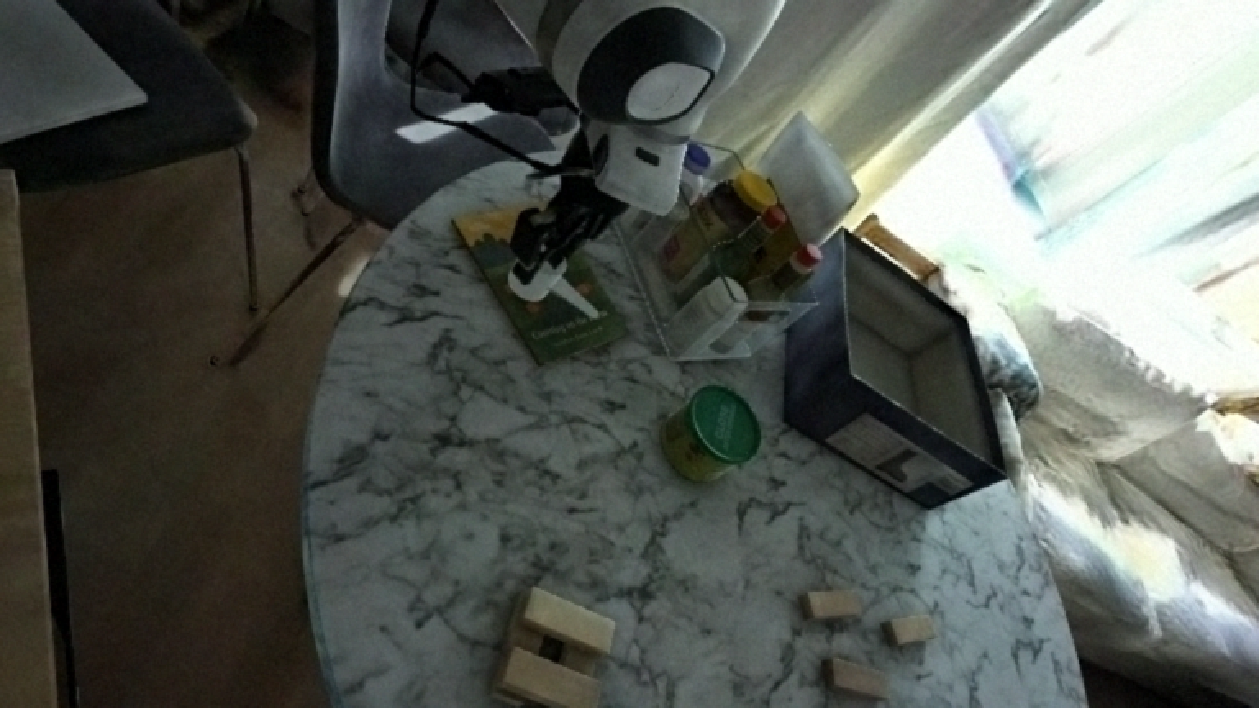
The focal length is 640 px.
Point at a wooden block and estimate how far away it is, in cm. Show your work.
Position in the image: (569, 626)
Opposite edges: (521, 602), (611, 640)
Apparent size = √((611 − 521)² + (640 − 602)²) = 98 px
Physical size ≈ 7.7 cm
Distance from the camera = focal length × physical size / apparent size = 640 × 7.7 / 98 = 50.3 cm
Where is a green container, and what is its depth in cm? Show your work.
Position in the image: (722, 408)
Opposite edges: (693, 394), (754, 455)
Apparent size = √((754 − 693)² + (455 − 394)²) = 86 px
Physical size ≈ 8.7 cm
Distance from the camera = focal length × physical size / apparent size = 640 × 8.7 / 86 = 64.7 cm
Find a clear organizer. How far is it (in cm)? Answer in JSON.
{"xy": [689, 325], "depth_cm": 72.3}
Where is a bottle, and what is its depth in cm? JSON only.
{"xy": [745, 246], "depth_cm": 71.6}
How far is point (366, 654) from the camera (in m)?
0.432
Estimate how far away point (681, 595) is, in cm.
59.0
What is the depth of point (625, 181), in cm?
46.8
